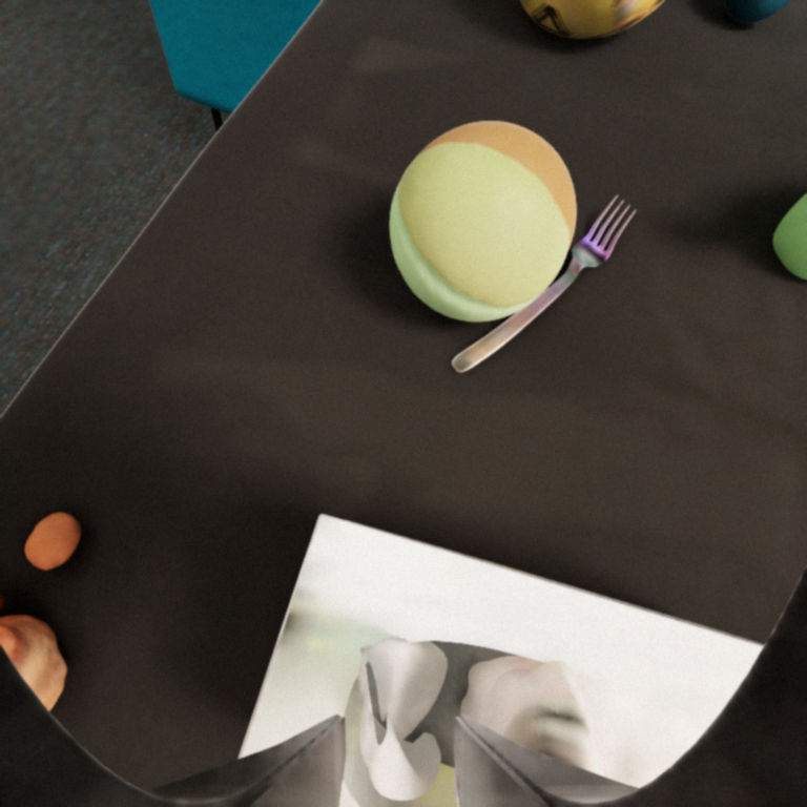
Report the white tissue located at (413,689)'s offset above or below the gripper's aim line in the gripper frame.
The up/down offset of the white tissue located at (413,689) from the tool axis, in the gripper's frame, is 1.2 in down.
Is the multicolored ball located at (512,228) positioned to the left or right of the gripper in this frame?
From the hand's current position, the multicolored ball located at (512,228) is to the right.
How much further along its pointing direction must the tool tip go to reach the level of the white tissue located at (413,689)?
The white tissue located at (413,689) lies ahead of the gripper tips, along the gripper axis, by 1.6 in.
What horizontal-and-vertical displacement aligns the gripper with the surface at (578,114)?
Aligning the claw with the surface at (578,114) in the gripper's frame takes 6.0 in to the right and 10.9 in up.
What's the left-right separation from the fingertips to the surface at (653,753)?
The left/right gap between the gripper fingers and the surface at (653,753) measures 3.3 in to the right.
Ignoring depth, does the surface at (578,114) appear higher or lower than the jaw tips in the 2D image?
In the 2D image, the surface at (578,114) appears higher than the jaw tips.
